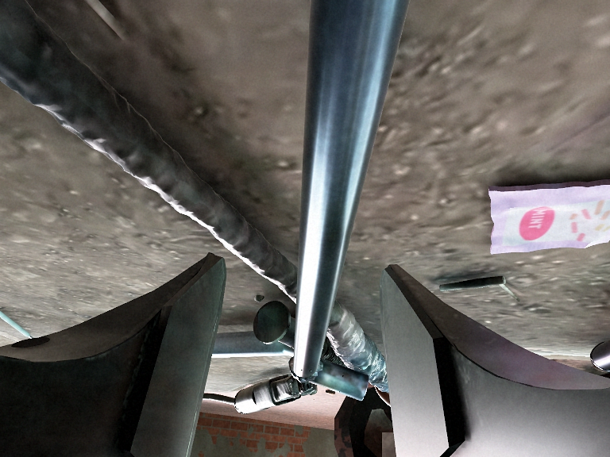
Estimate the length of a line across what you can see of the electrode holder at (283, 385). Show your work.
True size ≈ 3.1 cm
Edges: (270, 379), (278, 405)
Size in the image = √((278 - 270)² + (405 - 379)²) = 27 px
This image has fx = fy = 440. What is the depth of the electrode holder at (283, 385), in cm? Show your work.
Depth = focal length × true size / size in the image = 440 × 3.1 / 27 = 50.5 cm
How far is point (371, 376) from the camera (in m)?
0.353
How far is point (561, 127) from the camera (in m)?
0.132
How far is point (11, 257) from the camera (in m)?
0.296
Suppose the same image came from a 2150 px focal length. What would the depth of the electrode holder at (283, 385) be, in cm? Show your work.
Depth = focal length × true size / size in the image = 2150 × 3.1 / 27 = 246.9 cm
